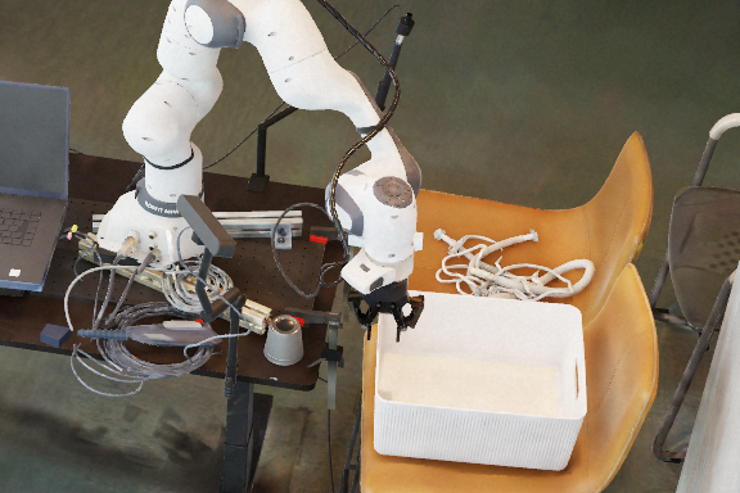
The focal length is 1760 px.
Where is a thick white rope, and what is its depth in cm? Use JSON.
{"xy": [586, 283], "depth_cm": 360.7}
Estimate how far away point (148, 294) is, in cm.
350.4
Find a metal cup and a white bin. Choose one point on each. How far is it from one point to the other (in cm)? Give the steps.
Metal cup: at (284, 351), depth ≈ 337.3 cm
White bin: at (491, 376), depth ≈ 340.8 cm
Offset in the image plane ≈ 40.3 cm
Depth offset = 340.8 - 337.3 = 3.5 cm
Total distance = √(offset in the image plane² + depth offset²) = √(40.3² + 3.5²) = 40.5 cm
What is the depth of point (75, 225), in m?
3.483
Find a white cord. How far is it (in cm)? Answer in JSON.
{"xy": [504, 289], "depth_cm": 358.6}
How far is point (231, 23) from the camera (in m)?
2.979
